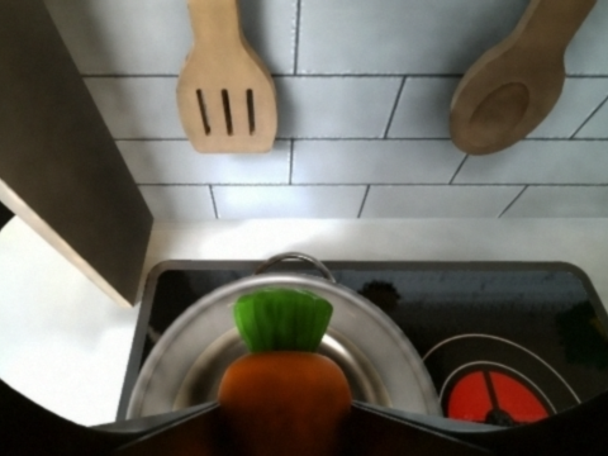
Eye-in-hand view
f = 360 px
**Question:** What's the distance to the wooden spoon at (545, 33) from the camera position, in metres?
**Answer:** about 0.129 metres

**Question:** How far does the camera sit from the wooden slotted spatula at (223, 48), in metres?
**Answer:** about 0.125 metres

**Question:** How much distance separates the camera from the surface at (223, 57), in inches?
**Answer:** about 5.0 inches

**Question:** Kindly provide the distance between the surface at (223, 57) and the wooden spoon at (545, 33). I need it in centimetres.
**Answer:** about 11.1 centimetres

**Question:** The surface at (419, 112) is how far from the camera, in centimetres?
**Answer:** about 18.3 centimetres

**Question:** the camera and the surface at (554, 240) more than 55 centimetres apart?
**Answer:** nope

